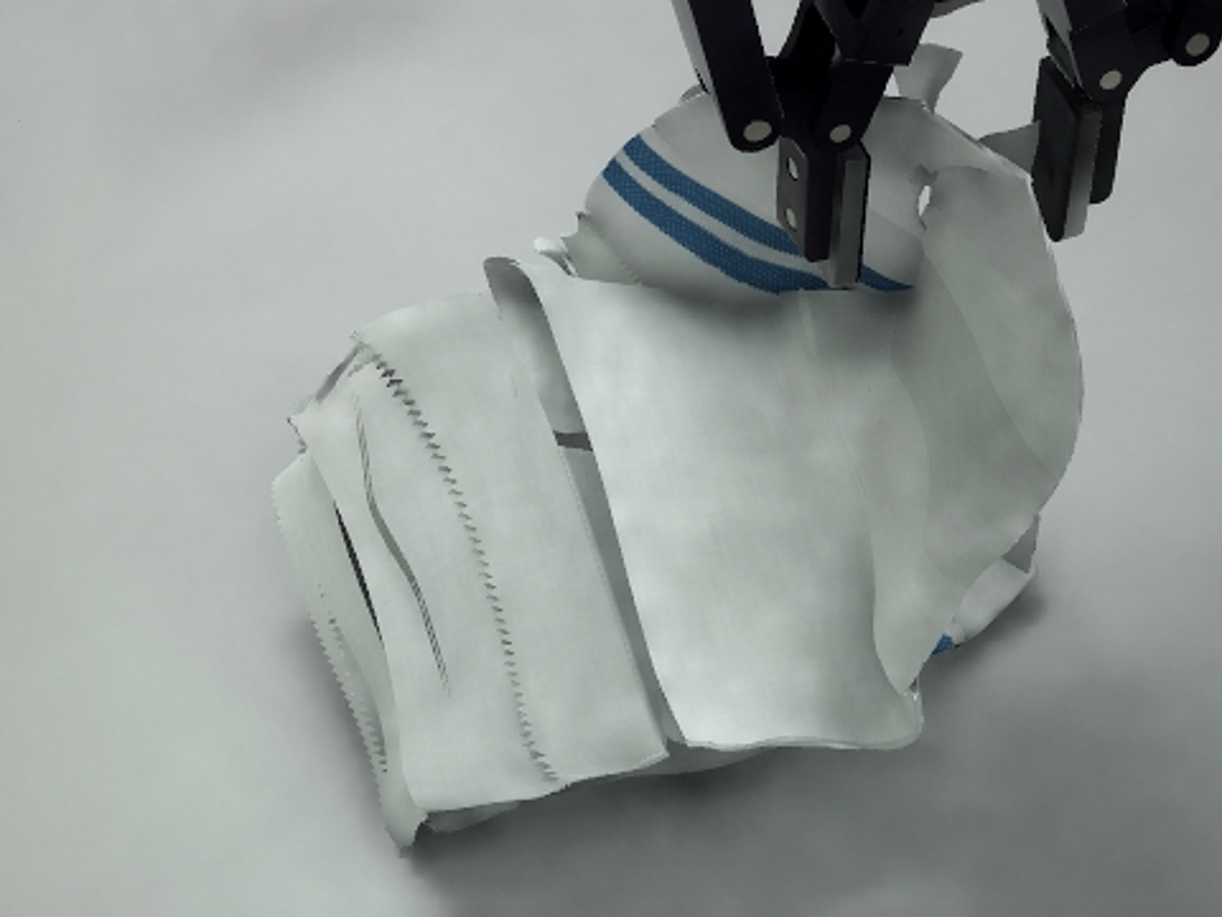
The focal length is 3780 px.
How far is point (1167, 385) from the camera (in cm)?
98.6
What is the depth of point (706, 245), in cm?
88.0
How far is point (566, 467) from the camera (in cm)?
87.2
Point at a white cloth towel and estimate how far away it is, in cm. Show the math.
Location: (617, 513)
Edge pixels: (623, 148), (744, 758)
Size in pixels = sqrt((744 - 623)^2 + (758 - 148)^2) = 622 px
True size ≈ 14.3 cm
Distance from the camera = focal length * true size / size in pixels = 3780 * 14.3 / 622 = 86.9 cm
